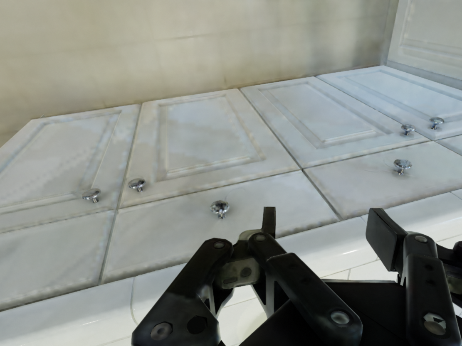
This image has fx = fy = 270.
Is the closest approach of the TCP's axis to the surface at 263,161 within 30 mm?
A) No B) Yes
A)
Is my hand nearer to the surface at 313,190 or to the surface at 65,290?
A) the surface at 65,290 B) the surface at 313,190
B)
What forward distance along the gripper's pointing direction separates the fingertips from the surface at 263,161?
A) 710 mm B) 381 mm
B)
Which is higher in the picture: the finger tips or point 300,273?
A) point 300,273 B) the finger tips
B)
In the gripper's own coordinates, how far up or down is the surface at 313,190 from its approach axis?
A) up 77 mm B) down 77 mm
B)
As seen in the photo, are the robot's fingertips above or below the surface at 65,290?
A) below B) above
B)
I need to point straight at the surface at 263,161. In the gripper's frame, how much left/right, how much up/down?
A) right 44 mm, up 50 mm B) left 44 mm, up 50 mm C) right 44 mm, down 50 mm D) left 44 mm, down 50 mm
D)
